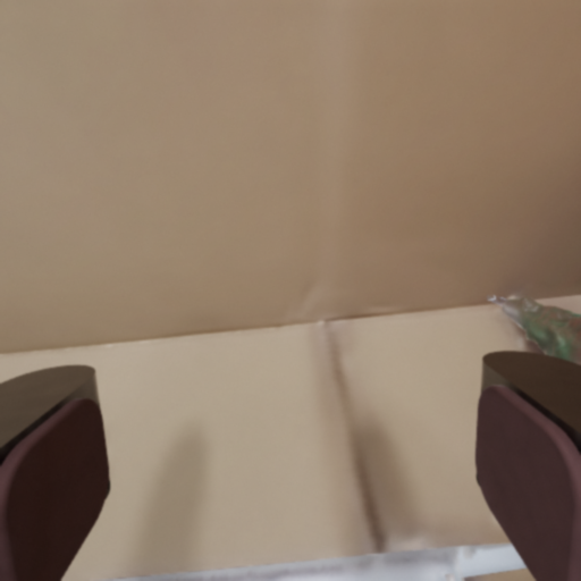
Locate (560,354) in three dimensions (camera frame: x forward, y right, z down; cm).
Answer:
(21.5, 17.8, 4.2)

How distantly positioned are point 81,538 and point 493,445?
9.1cm

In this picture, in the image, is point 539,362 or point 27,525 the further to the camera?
point 539,362

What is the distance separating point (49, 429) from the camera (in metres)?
0.061

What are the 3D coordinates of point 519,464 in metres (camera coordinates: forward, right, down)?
(0.063, 0.044, 0.034)

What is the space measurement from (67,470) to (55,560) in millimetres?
15

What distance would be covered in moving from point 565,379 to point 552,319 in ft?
0.684

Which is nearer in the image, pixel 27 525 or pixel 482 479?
pixel 27 525

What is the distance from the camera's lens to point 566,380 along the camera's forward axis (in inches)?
2.72

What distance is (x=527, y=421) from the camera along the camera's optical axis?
6.0 cm

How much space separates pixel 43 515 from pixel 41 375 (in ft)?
0.119

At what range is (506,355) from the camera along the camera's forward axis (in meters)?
0.085

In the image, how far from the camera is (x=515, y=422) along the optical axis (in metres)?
0.064

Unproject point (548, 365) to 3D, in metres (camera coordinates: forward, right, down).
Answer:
(0.077, 0.061, 0.018)

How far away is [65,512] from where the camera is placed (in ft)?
0.210

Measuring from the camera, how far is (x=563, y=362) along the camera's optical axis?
0.259ft

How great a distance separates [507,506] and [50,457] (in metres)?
0.091

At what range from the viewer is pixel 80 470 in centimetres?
6.9

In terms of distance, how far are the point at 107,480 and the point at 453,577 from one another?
185 mm

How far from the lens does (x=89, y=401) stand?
0.074 meters
